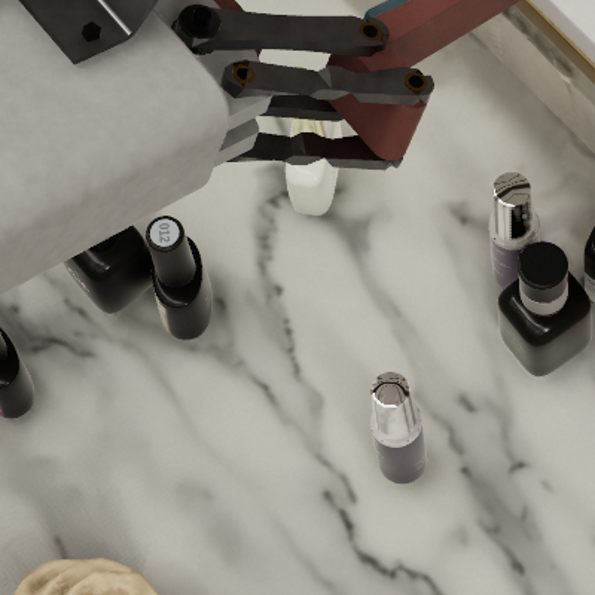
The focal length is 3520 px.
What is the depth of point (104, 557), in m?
1.402
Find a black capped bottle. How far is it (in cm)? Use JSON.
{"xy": [179, 308], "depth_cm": 140.1}
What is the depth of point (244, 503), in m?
1.407
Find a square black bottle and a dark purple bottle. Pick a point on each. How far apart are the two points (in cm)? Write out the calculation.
Square black bottle: at (540, 335), depth ≈ 138.0 cm
Dark purple bottle: at (409, 457), depth ≈ 137.5 cm
Offset across the image ≈ 7.0 cm
Depth offset = 138.0 − 137.5 = 0.5 cm
Distance = √(offset across the image² + depth offset²) = √(7.0² + 0.5²) = 7.0 cm
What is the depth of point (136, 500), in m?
1.410
